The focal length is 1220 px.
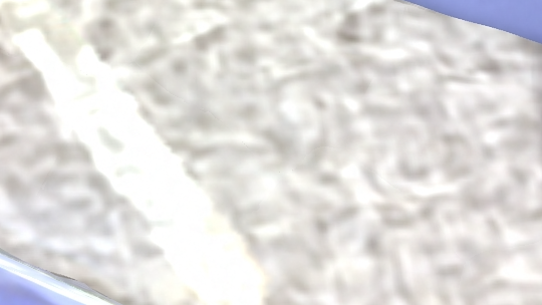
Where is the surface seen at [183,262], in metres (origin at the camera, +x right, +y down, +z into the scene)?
(-0.017, 0.021, 0.234)

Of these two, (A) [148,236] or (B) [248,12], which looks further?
(B) [248,12]

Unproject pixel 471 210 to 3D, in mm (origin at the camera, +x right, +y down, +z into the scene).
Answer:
(39, 11, 240)

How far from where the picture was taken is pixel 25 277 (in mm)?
204

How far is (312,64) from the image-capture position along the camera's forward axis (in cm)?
25.2

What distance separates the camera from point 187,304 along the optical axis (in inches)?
9.01

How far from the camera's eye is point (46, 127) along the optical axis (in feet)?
0.808

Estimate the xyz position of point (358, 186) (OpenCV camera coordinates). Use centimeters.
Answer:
(1.7, 0.7, 24.1)

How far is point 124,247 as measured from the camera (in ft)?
0.773

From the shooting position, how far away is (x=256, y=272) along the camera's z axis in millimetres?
233

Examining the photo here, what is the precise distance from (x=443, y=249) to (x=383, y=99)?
3.4cm

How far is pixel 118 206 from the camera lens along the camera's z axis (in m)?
0.238

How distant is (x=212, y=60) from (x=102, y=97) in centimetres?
2.4

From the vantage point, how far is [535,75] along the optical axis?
10.11 inches

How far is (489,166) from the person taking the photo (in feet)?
0.805

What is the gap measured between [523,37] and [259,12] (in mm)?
56

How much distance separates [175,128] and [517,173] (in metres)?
0.069

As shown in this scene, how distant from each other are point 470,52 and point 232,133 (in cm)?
5.4
